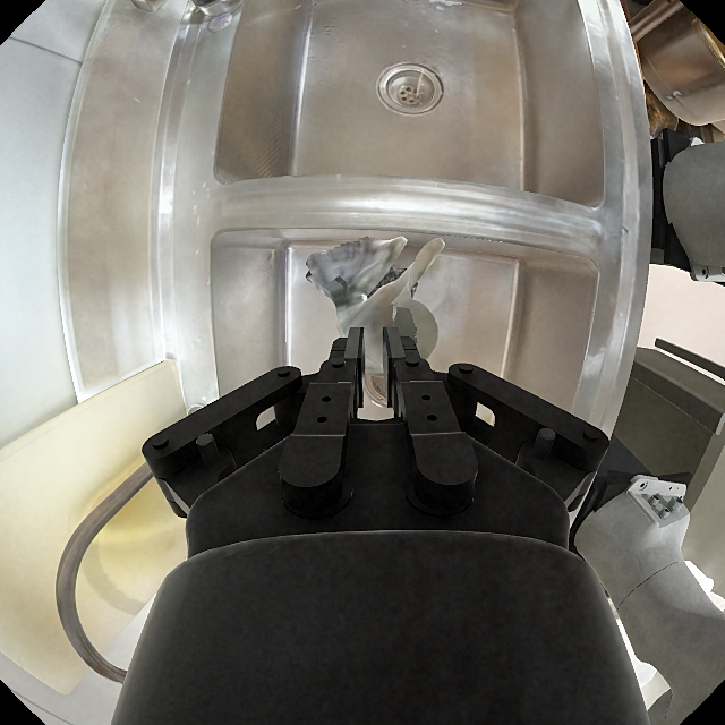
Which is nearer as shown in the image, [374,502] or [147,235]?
[374,502]

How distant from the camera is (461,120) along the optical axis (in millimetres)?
438

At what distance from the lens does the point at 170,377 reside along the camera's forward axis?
34.6cm

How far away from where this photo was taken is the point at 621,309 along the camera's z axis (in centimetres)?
27.8

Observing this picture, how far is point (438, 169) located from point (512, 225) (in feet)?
0.88

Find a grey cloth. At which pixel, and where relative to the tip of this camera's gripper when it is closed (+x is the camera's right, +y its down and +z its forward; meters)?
(330,274), offset (-0.029, -0.059, 0.080)

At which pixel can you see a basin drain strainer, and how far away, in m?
(417, 87), 0.453 m

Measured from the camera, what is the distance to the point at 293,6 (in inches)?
12.45

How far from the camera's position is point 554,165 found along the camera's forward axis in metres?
0.35

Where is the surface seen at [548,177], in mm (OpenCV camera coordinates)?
(264, -263, 367)

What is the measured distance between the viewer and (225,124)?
275mm

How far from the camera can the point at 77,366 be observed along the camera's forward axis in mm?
245

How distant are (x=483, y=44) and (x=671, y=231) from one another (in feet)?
1.53

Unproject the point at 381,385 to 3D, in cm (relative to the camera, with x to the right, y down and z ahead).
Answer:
(3.6, 4.4, 63.0)

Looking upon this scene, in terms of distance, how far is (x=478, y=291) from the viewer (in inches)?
20.44

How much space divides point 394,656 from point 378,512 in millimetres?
44

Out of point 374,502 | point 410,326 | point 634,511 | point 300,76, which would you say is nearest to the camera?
point 374,502

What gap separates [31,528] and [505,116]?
81.0 centimetres

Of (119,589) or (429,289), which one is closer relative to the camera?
(119,589)
